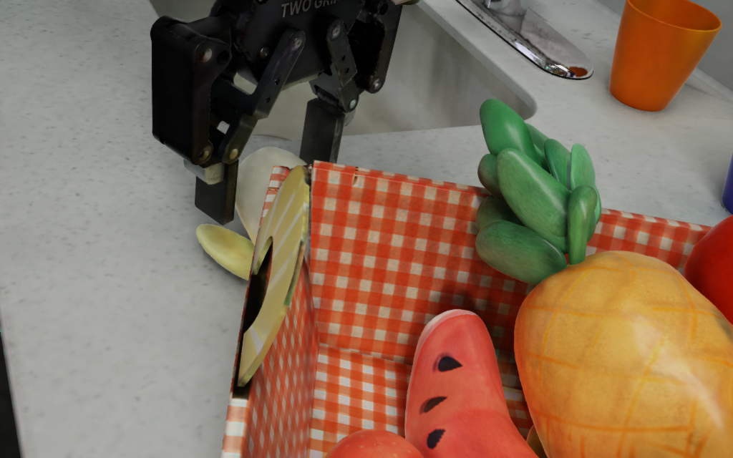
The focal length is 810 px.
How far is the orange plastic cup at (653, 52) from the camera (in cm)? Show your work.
Physical span ≈ 6.7 cm
Endpoints: (615, 43), (698, 63)
Apparent span = √((698 − 615)² + (63 − 43)²) = 85 px
Depth = focal length × physical span ÷ apparent span = 810 × 6.7 ÷ 85 = 63.8 cm
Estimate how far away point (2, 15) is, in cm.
61.5
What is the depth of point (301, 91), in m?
0.93
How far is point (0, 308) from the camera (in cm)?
38.1
